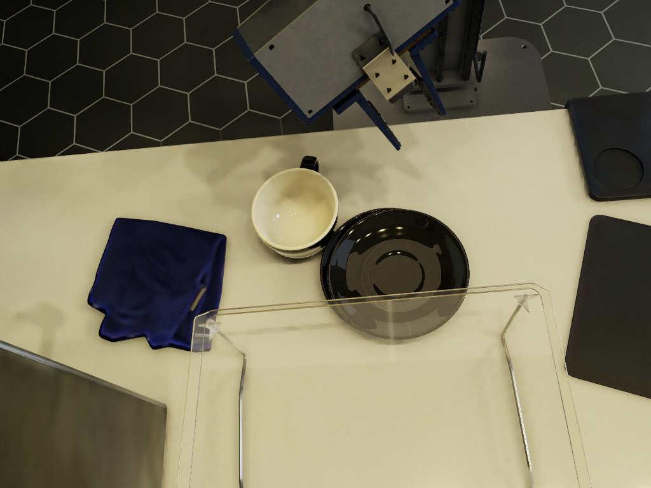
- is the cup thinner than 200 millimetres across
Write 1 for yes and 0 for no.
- 1
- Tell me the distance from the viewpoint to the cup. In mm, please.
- 718 millimetres.
